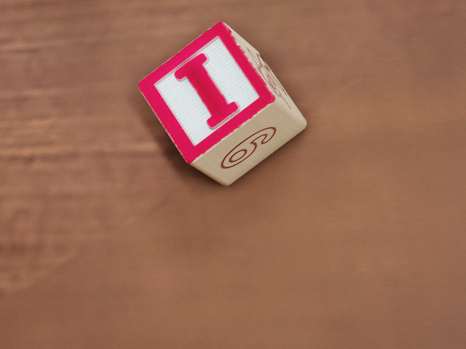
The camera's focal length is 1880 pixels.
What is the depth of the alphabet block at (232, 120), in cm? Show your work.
Physical size ≈ 4.0 cm
Edge pixels: (180, 50), (262, 160)
Apparent size = √((262 − 180)² + (160 − 50)²) = 137 px
Distance from the camera = focal length × physical size / apparent size = 1880 × 4.0 / 137 = 54.9 cm
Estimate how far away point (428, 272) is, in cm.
50.0
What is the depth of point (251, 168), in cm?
52.4
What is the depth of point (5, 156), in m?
0.552
